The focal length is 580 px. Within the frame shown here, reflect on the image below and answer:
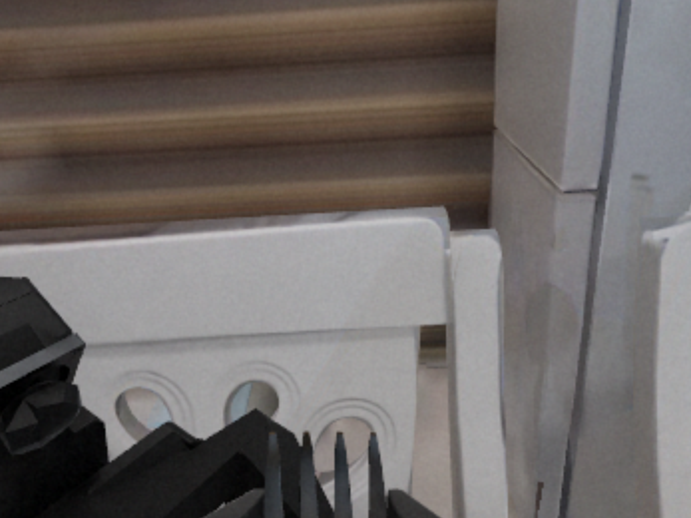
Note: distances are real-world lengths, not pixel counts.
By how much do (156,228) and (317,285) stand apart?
10.4 centimetres

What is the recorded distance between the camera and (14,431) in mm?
117

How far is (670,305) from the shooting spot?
1.143 ft

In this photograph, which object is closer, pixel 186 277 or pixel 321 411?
pixel 186 277

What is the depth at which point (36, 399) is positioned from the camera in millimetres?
120

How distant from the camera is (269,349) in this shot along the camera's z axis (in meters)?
0.356

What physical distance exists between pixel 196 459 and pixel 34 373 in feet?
0.254

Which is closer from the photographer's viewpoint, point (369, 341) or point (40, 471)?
point (40, 471)

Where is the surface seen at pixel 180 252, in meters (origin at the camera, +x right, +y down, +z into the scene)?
(-0.095, -0.004, 0.336)

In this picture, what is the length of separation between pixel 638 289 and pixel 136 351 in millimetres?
319

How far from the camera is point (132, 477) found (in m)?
0.175

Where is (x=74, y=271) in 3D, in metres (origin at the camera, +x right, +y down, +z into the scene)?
(-0.157, 0.008, 0.339)

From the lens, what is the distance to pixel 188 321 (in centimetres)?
34.2

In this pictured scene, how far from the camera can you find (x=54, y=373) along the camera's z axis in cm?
13.2

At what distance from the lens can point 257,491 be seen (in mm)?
106

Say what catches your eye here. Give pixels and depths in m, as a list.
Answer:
- silver fork [305,497]: 0.101 m

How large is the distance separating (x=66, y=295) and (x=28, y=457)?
0.693ft
